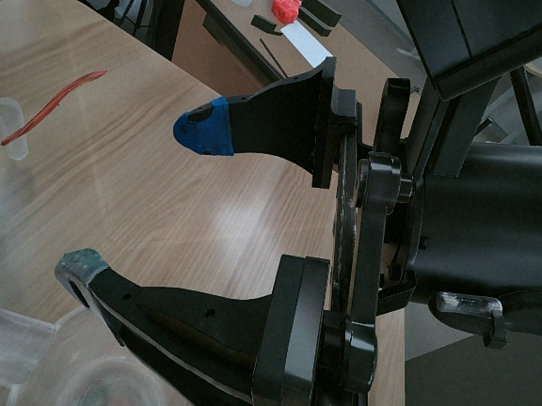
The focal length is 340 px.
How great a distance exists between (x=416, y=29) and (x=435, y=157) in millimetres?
37

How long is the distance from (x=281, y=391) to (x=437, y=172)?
0.07m

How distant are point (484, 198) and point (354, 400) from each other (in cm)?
6.3

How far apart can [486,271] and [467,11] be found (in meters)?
0.07

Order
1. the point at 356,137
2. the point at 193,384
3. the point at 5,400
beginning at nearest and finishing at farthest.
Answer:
the point at 193,384
the point at 356,137
the point at 5,400

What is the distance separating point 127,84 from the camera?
41.5cm

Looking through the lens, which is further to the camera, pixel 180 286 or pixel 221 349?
pixel 180 286

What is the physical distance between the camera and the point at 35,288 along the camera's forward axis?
0.759 feet

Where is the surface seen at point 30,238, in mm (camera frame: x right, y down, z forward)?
(-184, 27, 250)

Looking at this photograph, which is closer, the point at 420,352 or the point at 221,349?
the point at 221,349

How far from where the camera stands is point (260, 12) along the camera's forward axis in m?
0.75

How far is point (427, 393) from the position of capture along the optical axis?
111.2 centimetres

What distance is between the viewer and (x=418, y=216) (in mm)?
99

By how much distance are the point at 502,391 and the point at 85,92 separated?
1.14 m

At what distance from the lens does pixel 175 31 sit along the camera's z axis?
68.37 inches

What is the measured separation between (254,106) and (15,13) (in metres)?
0.41

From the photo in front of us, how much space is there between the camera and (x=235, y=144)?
0.18 m

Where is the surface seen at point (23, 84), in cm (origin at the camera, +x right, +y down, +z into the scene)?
(-25.4, -12.2, 33.4)

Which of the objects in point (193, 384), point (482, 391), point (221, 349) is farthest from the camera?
point (482, 391)

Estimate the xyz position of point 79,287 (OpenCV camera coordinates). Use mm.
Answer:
(-55, 24, 94)

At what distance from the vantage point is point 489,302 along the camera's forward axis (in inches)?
3.80

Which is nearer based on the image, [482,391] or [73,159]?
[73,159]

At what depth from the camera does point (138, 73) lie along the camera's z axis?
17.27 inches
